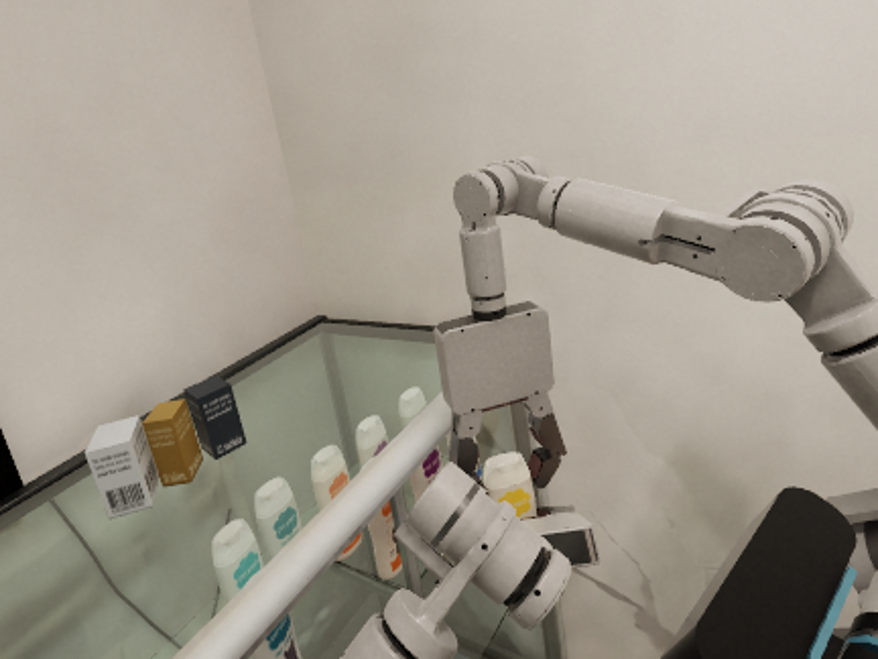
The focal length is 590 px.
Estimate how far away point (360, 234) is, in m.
1.375
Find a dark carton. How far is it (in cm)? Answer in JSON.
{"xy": [210, 403], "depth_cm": 93.3}
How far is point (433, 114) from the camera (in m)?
1.171
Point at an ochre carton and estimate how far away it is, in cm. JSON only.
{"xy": [165, 436], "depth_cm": 87.6}
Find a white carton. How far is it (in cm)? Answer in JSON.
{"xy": [129, 489], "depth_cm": 84.0}
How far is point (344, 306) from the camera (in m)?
1.479
